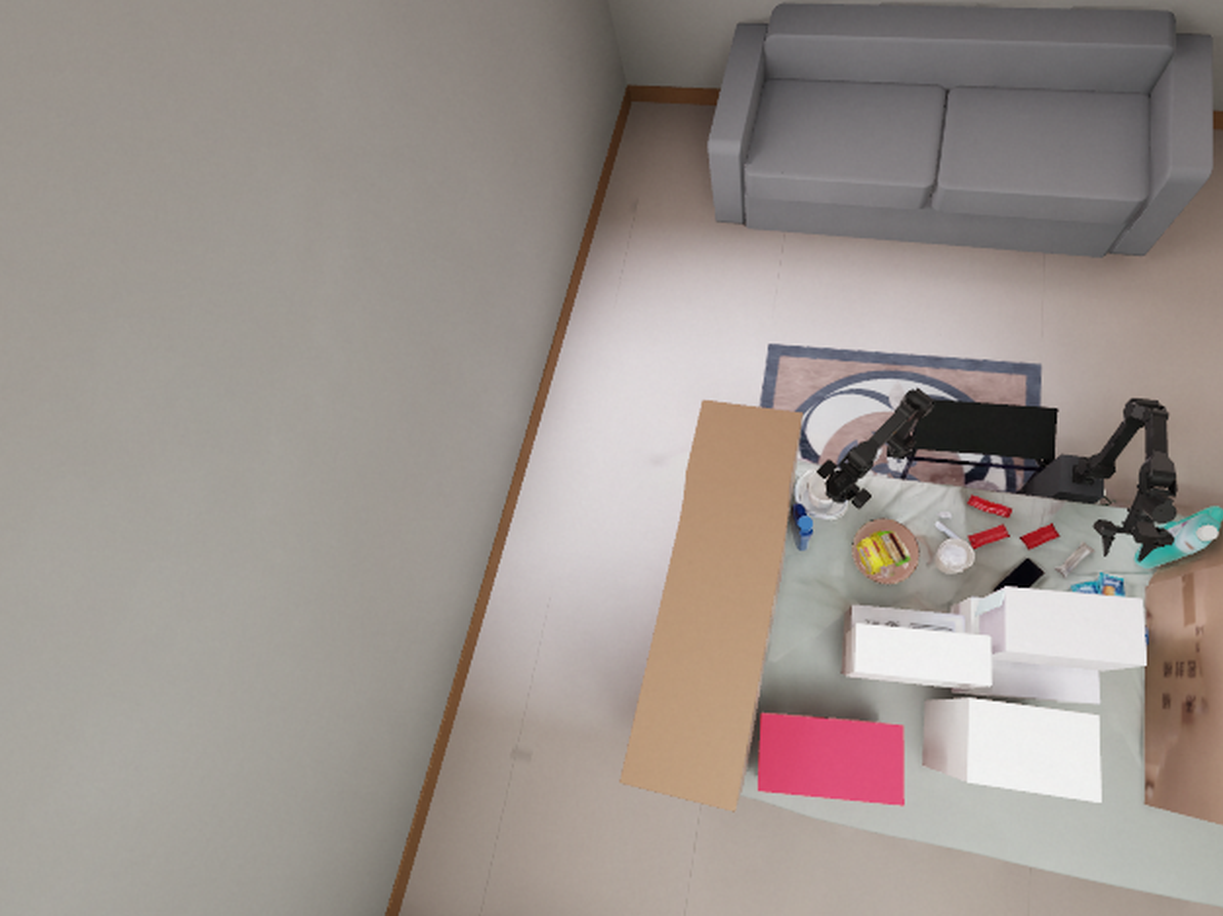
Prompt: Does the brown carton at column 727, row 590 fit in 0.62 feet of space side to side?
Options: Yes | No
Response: No

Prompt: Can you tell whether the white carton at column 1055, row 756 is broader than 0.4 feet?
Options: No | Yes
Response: Yes

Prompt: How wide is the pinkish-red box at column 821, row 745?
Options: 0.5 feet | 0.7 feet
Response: 0.7 feet

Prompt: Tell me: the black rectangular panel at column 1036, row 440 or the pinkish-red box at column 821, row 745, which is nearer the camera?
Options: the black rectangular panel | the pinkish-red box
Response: the pinkish-red box

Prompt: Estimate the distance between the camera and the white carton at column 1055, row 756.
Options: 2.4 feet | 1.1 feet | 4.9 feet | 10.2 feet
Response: 4.9 feet

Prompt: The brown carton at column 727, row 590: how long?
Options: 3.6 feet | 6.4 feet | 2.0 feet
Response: 3.6 feet

